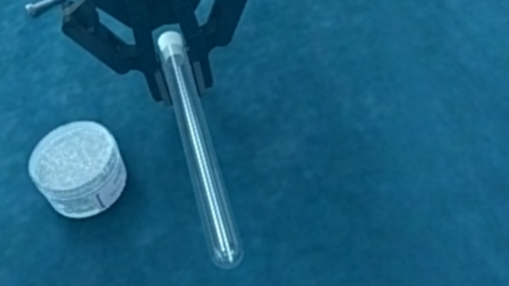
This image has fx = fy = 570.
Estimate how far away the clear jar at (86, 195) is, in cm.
40.0
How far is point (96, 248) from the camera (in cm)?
38.2
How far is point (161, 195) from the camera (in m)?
0.40
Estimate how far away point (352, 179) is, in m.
0.38
